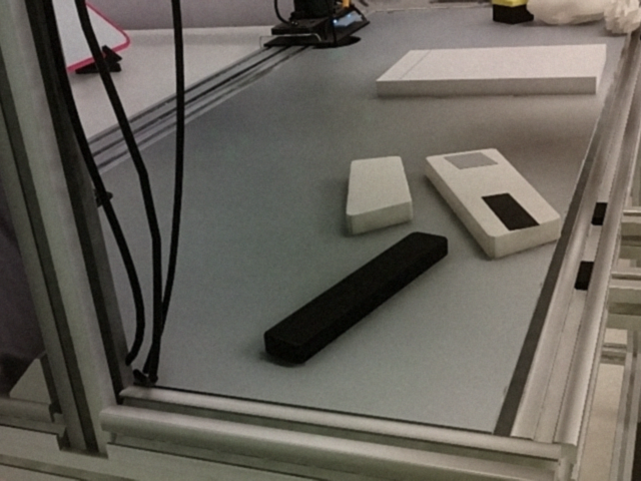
What is the distance between the camera and the flat white carton at column 474, row 69? Answer: 97.4cm
what depth is the black bar at column 352, row 296 at Answer: 51.6cm
Need depth of the plain white block at column 391, row 200 from the camera. Answer: 64.0cm
Pixel column 503, row 391 or the small crumpled paper at column 621, row 12, farther from camera? Answer: The small crumpled paper at column 621, row 12
I'm trying to figure out if pixel column 391, row 427 or pixel column 550, row 58 is closer to the camera. Which? Answer: Pixel column 391, row 427
If I drew a straight line from pixel column 355, row 120 to the black bar at column 352, row 296, how long would it be? Answer: 42.1cm
